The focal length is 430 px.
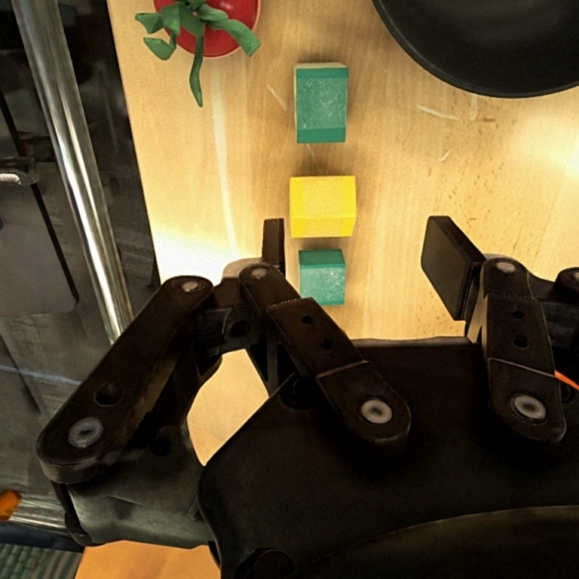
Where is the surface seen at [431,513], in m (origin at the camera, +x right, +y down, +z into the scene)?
(0.021, 0.033, 0.063)

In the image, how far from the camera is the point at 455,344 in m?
0.095

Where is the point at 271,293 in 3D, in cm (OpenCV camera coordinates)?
(-0.4, 0.1, 10.8)

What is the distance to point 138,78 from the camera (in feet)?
0.834

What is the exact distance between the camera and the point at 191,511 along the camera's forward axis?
2.80 inches

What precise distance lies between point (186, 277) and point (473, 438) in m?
0.077

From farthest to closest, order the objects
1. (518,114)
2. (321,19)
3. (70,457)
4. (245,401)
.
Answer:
(245,401), (518,114), (321,19), (70,457)

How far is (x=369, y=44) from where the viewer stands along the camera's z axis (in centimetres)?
24.8

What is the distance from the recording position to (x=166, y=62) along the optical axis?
0.822 ft

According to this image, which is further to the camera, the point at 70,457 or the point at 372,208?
the point at 372,208

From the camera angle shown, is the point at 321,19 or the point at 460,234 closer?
the point at 460,234

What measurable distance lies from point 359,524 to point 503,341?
48mm

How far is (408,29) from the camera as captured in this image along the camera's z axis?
0.217m

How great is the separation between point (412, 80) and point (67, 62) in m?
0.218

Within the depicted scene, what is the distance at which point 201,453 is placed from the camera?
432 mm

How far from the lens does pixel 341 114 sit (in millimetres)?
230

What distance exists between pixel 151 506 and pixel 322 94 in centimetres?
21.1
